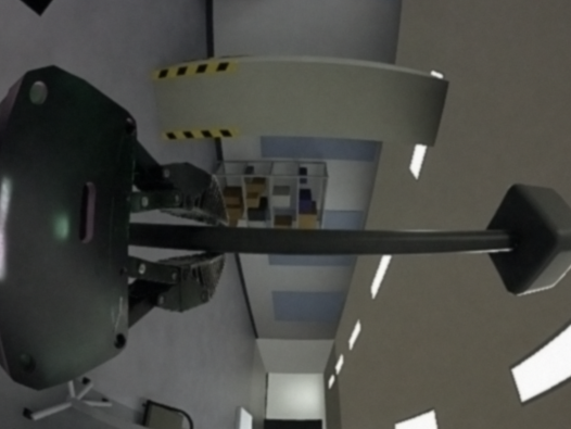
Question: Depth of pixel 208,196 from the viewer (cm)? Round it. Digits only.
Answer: 16

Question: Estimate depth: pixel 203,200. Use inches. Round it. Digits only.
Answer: 6

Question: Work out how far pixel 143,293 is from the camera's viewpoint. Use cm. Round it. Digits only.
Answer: 10

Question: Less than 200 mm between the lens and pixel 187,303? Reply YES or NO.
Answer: YES.

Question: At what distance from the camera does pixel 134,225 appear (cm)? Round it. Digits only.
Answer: 17

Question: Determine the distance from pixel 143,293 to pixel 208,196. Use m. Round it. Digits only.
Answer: 0.07

